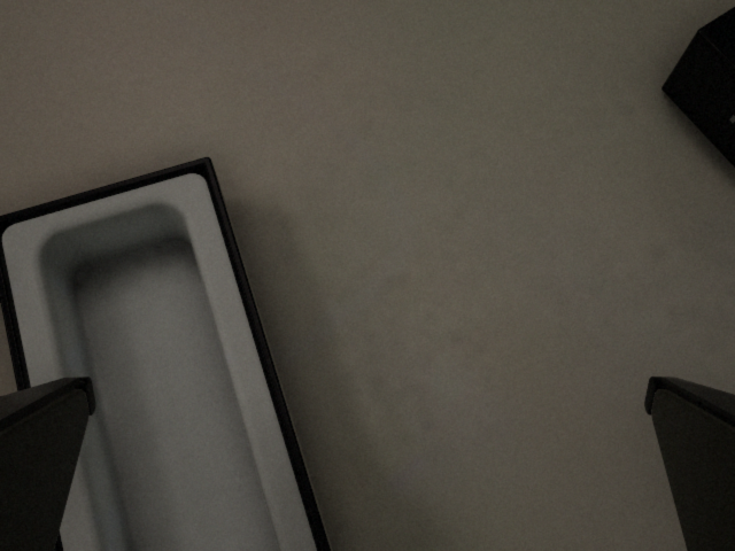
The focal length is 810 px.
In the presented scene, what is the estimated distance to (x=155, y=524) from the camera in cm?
15.9

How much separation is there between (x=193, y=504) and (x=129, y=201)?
0.062 metres

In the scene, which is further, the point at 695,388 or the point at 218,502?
the point at 218,502

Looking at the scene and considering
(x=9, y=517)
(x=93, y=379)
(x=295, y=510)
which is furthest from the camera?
(x=93, y=379)

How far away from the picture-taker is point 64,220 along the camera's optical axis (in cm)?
16.2

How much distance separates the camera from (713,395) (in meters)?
0.102

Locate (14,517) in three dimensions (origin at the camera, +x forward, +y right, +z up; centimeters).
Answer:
(9.0, -4.0, -2.7)

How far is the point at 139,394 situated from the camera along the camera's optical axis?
16.8 centimetres

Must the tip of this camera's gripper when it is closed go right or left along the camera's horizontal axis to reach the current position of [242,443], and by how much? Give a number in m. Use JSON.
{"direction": "left", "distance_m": 0.026}

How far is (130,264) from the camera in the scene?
0.177 metres

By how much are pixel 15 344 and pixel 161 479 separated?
0.039 metres

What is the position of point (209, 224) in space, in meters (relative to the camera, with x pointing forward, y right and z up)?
(0.162, -0.032, 0.010)

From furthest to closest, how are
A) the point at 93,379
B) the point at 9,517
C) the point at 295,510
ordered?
the point at 93,379
the point at 295,510
the point at 9,517

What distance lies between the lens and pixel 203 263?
159mm

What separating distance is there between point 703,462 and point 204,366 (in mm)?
104

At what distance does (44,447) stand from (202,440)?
0.068 m

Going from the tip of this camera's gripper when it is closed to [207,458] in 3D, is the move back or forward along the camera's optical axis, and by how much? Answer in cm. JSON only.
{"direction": "forward", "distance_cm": 4.8}

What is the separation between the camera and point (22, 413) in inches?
3.72

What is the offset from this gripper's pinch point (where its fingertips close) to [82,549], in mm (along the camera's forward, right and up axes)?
(25, -50, -31)

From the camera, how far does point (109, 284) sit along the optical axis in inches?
6.92

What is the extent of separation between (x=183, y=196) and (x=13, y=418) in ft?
0.259

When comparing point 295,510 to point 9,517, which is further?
point 295,510

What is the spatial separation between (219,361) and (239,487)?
26mm

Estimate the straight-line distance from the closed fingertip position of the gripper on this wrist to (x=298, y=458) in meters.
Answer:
0.037

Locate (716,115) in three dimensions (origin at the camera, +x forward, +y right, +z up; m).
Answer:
(0.186, 0.080, 0.037)

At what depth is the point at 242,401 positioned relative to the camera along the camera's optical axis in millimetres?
150
